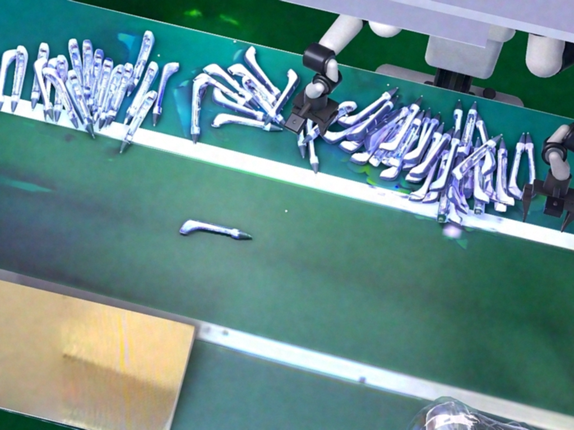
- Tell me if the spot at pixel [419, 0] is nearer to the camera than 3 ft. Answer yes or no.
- no
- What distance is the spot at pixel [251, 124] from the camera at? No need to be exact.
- The camera is 11 ft from the spot at pixel [251, 124].
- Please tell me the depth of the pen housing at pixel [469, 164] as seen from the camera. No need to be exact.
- Around 10 ft.
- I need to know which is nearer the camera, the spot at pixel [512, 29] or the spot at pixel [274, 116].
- The spot at pixel [512, 29] is nearer the lens.
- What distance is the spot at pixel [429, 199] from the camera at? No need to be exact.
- About 10 ft from the camera.
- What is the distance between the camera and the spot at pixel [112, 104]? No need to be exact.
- Roughly 11 ft from the viewpoint.
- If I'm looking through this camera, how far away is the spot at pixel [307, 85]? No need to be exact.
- About 10 ft from the camera.
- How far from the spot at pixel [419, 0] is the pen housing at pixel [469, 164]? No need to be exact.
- 4 ft
